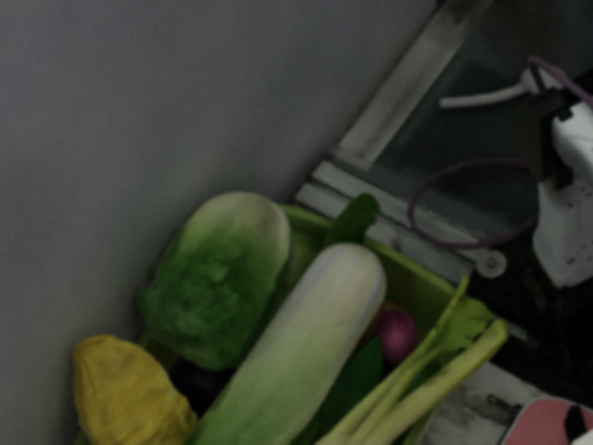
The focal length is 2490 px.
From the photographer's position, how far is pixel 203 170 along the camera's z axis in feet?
7.495

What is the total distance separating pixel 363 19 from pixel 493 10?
0.535 feet

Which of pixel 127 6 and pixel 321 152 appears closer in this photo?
pixel 127 6

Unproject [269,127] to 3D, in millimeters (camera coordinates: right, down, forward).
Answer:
(-26, -90, 2372)

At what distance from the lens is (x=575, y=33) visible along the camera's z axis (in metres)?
2.516

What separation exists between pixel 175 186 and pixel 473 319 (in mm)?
296

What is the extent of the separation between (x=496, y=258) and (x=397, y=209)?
123 mm

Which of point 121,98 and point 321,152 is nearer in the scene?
point 121,98

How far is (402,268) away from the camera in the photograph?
231.4cm

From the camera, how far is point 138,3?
80.41 inches

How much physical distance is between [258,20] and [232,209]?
172mm

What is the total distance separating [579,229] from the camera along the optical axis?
210.4 cm

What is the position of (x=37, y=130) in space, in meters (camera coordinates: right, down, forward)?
(-0.207, -0.073, 1.990)

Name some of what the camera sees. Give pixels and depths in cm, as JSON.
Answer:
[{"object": "celery", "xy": [382, 421], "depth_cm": 219.5}, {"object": "purple onion", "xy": [396, 336], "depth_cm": 229.0}]

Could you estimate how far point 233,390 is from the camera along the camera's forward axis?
7.242ft

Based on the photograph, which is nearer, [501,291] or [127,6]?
[127,6]

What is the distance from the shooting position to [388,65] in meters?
2.559

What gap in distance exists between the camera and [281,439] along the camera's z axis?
219.9cm
